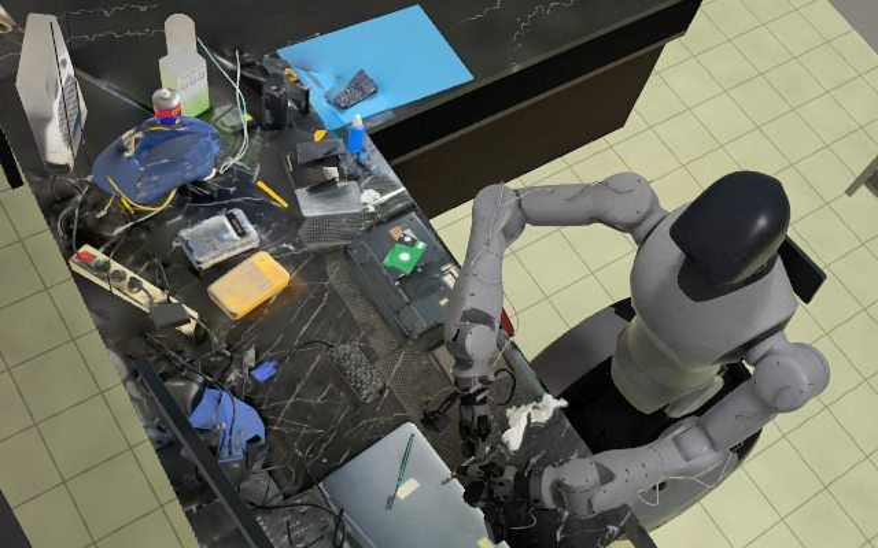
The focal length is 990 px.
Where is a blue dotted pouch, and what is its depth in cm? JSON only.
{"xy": [144, 169], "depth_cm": 230.6}
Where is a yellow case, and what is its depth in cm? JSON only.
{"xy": [251, 281], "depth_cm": 230.4}
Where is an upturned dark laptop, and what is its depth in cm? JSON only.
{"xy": [406, 304], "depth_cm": 233.3}
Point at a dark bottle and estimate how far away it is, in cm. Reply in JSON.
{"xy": [276, 100], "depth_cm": 245.3}
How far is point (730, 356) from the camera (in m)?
1.96
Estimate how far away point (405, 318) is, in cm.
231.5
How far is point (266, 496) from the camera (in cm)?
210.0
